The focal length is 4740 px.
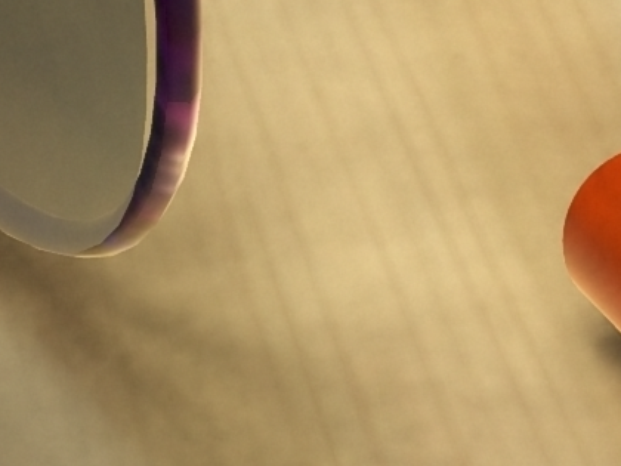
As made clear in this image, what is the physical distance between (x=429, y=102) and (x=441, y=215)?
0.106ft

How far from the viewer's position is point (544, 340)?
495 millimetres

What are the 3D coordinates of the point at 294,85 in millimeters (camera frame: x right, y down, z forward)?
(-2, -18, 576)

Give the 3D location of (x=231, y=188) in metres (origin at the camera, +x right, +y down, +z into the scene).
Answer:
(-0.009, -0.005, 0.554)

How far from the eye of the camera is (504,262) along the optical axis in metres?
0.52

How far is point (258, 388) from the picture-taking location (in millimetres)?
504

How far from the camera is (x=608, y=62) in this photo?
555 millimetres

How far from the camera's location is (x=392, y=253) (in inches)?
20.67

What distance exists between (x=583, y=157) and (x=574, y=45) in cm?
3.3

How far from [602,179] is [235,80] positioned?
108mm

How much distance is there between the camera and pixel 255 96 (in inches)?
22.69

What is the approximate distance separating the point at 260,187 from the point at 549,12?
0.153ft

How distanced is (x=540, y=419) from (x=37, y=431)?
0.06 meters

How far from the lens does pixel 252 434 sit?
495mm

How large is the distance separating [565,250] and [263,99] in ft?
0.31

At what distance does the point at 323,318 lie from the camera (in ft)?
1.69

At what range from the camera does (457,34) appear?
576 mm

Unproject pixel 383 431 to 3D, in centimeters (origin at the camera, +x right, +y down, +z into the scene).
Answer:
(0.8, 2.0, 48.7)
